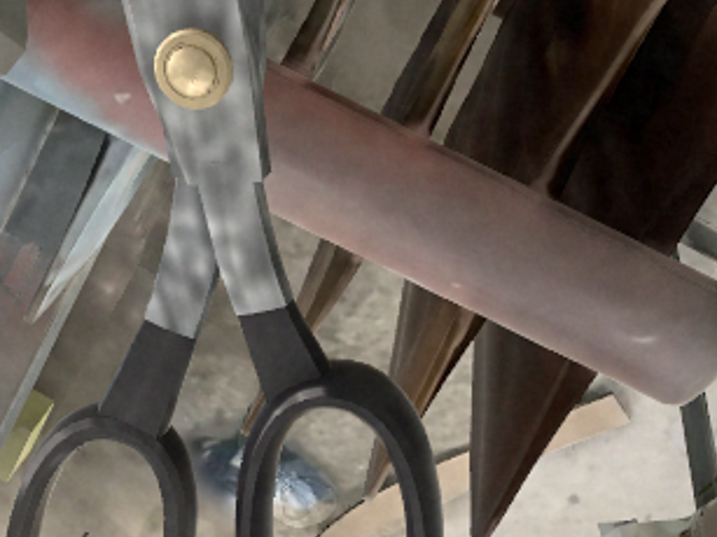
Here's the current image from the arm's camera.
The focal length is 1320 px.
1. Is distance camera to the rusty radiator at pixel (631, 66) smaller than 1500 millimetres? Reply YES or NO.
YES
2. ok so the point at (648, 197) and the point at (241, 103), which one is further away from the camera in this shot
The point at (648, 197)
3. The point at (395, 512) vs the point at (281, 309): is the first one farther from the camera? Reply YES or NO.
YES
4. Check which of the point at (276, 423) and the point at (71, 472) is farther from the camera.
The point at (71, 472)
5. What's the distance from my viewpoint to the point at (379, 416)?
Around 235 millimetres
6. I want to know how far the point at (379, 416) is from the rusty radiator at pixel (631, 66).
Around 483 millimetres
7. Estimate, in the real 3D scene, the distance from the point at (281, 309) to the point at (395, 512).
Around 1255 millimetres
8. Q: distance between the point at (648, 197) and the point at (241, 103)?
Around 325 millimetres
